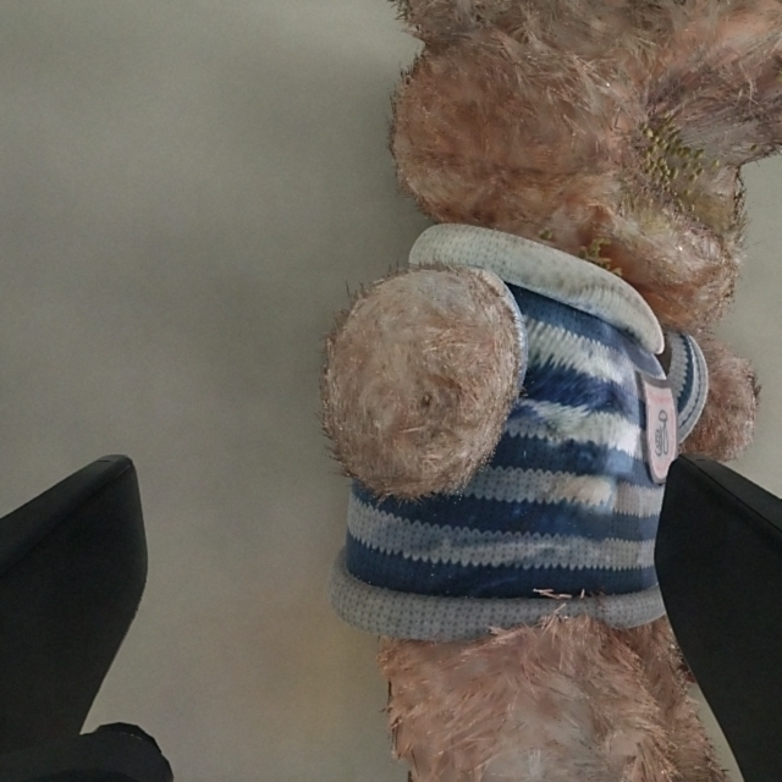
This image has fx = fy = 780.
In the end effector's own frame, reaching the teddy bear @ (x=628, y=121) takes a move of 55 mm to the right, 48 mm up and 93 mm forward.
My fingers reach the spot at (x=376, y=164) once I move 7 mm to the left, 26 mm up and 178 mm forward.
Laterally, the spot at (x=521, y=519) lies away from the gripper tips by 27 mm to the right.
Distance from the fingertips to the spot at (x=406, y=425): 13 mm.
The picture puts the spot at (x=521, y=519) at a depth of 173 mm.
